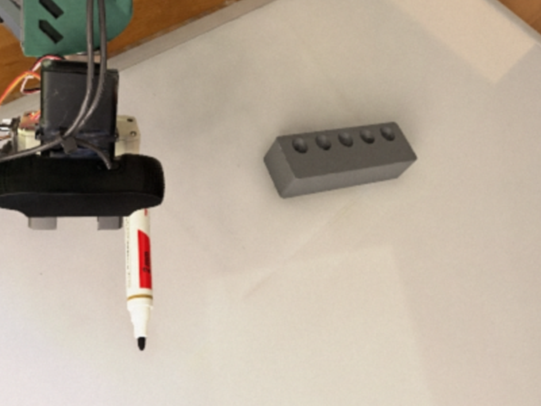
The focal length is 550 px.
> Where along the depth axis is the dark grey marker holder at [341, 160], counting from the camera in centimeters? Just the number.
52
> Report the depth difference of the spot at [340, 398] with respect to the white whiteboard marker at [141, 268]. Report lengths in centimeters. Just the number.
10
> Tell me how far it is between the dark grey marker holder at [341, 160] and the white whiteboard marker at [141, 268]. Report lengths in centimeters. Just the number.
25
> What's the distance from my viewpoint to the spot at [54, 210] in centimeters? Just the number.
29
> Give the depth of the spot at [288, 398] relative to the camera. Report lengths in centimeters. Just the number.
43
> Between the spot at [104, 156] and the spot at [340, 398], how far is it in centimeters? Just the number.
27
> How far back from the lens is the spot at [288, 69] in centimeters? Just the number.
61
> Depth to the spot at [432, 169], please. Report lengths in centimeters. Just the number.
61
